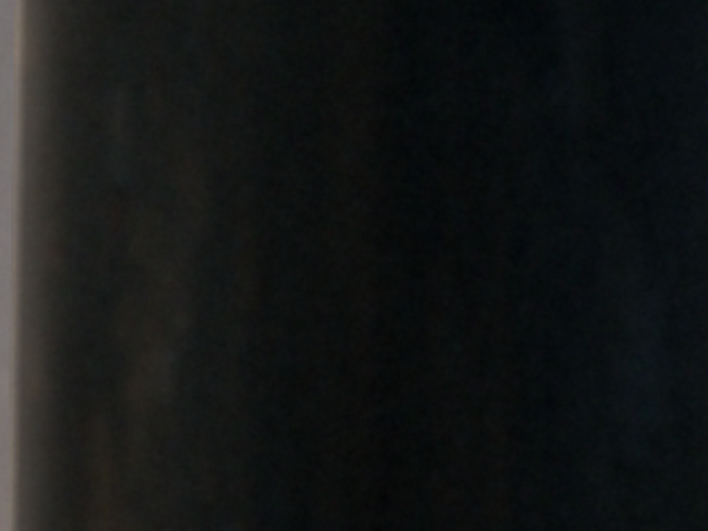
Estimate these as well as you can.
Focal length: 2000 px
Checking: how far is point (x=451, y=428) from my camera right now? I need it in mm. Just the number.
49
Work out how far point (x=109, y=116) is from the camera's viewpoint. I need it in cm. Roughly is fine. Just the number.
5
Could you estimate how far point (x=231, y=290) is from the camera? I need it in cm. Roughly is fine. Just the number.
5
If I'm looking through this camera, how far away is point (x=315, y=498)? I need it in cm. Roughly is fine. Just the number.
5
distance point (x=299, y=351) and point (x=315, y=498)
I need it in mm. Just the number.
4
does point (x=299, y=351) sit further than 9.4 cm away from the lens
no
